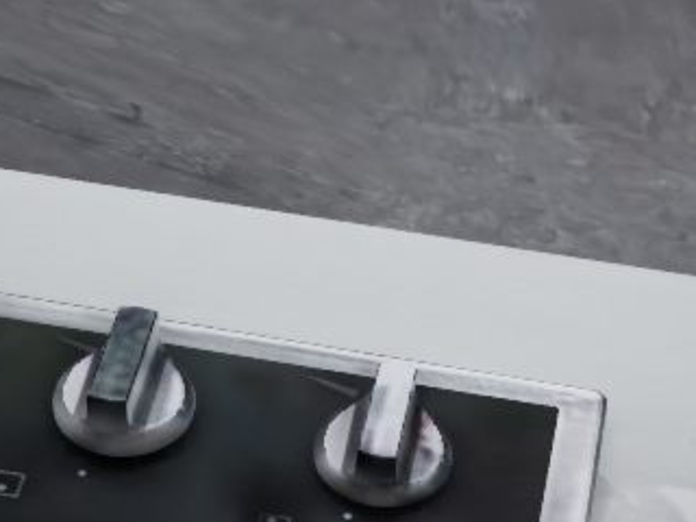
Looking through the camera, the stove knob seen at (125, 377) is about 0.7 m away.
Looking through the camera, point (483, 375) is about 0.8 m away.
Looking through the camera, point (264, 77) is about 2.3 m away.
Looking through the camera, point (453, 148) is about 2.3 m away.
